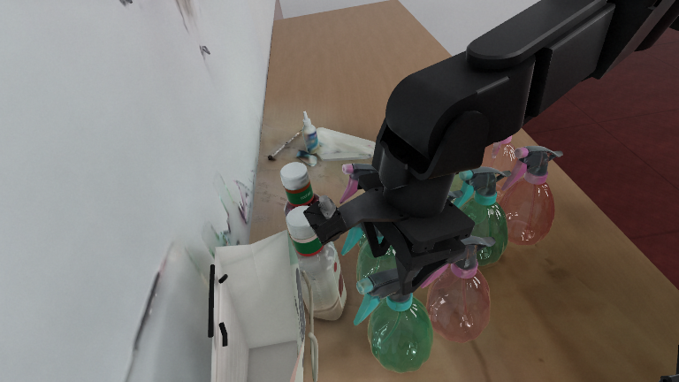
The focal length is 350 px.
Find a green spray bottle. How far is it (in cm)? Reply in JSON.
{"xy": [391, 330], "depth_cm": 42.8}
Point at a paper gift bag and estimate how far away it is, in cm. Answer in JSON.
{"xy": [240, 286], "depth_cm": 42.9}
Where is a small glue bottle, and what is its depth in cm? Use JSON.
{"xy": [308, 141], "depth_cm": 86.5}
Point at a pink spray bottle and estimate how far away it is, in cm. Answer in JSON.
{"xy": [528, 210], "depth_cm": 55.4}
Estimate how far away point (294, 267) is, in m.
0.387
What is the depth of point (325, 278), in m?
0.475
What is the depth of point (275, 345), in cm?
53.7
